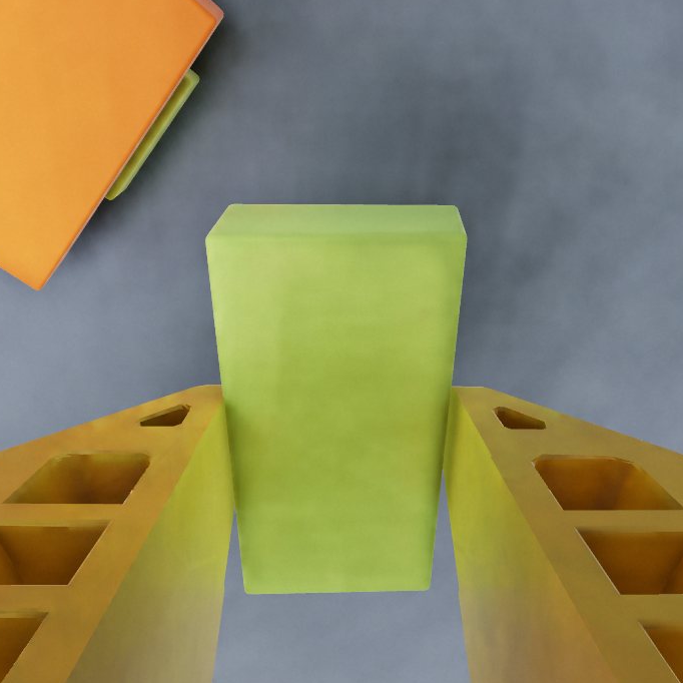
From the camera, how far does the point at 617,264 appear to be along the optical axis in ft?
0.469

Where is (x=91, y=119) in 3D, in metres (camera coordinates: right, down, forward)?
(-0.042, -0.037, 0.100)

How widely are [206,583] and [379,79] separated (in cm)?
9.8

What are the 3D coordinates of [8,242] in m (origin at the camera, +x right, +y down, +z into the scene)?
(-0.062, -0.018, 0.111)

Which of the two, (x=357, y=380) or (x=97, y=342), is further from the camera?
(x=97, y=342)

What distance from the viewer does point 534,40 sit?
0.118 meters

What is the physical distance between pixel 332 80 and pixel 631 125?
64 mm

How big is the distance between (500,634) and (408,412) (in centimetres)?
2.9

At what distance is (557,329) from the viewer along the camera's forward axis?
15.1cm

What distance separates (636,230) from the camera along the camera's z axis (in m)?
0.139

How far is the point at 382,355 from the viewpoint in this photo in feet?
0.254

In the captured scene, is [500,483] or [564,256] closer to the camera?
[500,483]

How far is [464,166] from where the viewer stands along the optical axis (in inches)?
5.12

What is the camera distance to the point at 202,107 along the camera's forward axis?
122 mm

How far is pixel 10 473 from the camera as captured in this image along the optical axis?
6.2cm

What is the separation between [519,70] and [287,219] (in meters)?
0.075

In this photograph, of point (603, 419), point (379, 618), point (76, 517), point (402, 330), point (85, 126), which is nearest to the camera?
point (76, 517)
